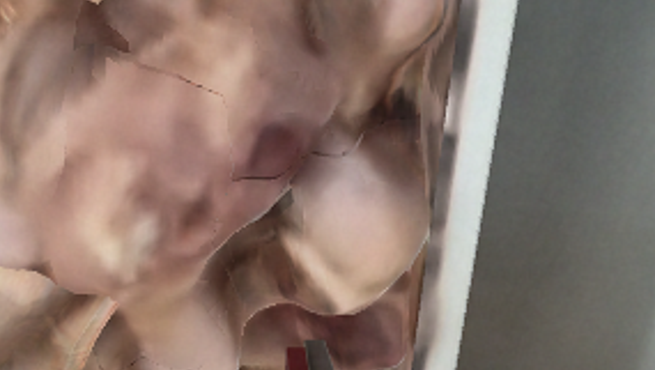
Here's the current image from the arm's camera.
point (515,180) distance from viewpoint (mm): 412
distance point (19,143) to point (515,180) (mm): 208
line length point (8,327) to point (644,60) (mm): 236
